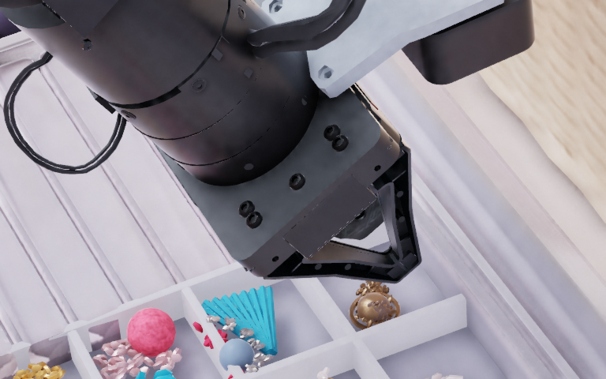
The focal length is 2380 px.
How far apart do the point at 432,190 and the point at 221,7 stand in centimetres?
19.0

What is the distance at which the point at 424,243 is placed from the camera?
0.901 metres

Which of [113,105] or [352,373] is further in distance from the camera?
[352,373]

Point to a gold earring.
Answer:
(375, 311)

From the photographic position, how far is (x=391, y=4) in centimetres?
78.6

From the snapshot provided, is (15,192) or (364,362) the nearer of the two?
(364,362)

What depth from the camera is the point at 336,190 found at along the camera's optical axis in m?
0.774

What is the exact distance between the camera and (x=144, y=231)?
0.928 m

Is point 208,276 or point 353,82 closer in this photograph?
point 353,82

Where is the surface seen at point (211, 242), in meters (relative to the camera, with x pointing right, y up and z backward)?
(-0.035, -0.020, -0.910)

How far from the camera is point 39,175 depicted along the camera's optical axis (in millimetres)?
942

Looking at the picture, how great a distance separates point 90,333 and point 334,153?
0.156 m

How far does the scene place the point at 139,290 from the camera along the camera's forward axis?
89.3cm

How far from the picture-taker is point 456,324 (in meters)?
0.887

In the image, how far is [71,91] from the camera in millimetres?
976

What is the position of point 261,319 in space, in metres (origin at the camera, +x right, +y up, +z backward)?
(-0.015, -0.048, -0.883)

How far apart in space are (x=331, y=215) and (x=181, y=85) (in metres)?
0.071

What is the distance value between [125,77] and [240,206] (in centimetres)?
7.0
